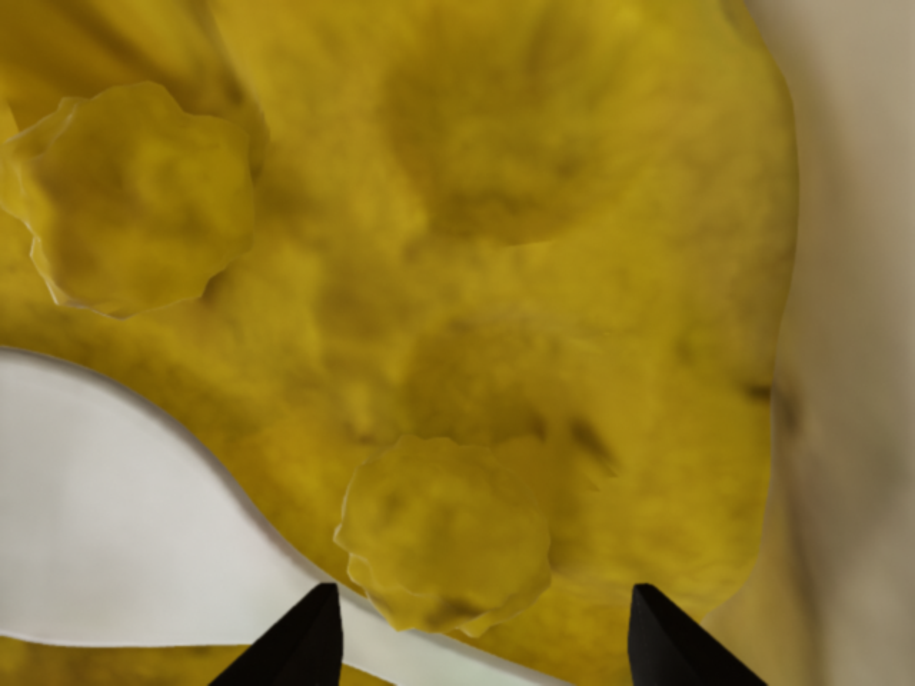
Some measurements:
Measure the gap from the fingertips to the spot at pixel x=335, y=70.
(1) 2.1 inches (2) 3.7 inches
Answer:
(2) 3.7 inches
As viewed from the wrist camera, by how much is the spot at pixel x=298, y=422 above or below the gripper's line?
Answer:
Up by 0.4 inches
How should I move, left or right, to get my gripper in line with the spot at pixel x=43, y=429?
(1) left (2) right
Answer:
(1) left
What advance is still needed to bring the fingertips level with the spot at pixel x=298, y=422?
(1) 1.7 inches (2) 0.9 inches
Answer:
(1) 1.7 inches
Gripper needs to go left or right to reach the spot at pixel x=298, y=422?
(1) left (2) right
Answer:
(1) left
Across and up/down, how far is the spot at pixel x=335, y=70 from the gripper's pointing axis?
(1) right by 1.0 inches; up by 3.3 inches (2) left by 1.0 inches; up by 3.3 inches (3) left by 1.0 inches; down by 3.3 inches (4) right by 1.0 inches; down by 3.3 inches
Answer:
(2) left by 1.0 inches; up by 3.3 inches
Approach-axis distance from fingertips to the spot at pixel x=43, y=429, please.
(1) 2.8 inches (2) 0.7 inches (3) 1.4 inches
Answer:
(3) 1.4 inches
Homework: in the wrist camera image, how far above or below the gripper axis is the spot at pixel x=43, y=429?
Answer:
Up by 0.5 inches
